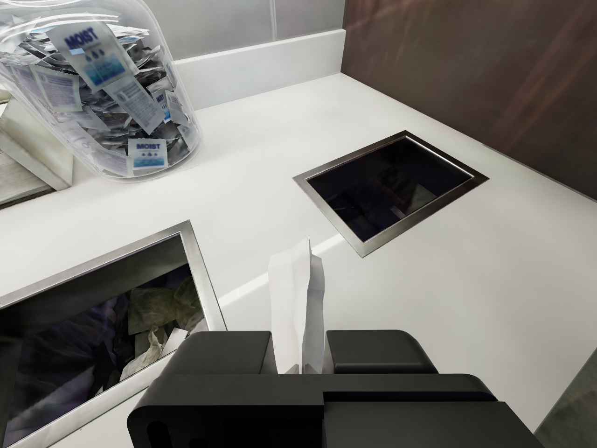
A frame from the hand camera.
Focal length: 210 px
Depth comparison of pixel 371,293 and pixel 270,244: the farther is pixel 270,244.
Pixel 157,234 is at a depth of 30.6 cm.
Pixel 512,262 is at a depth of 27.0 cm.
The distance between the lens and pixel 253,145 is 43.7 cm.
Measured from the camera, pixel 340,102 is 54.5 cm away.
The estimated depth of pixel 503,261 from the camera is 27.0 cm.
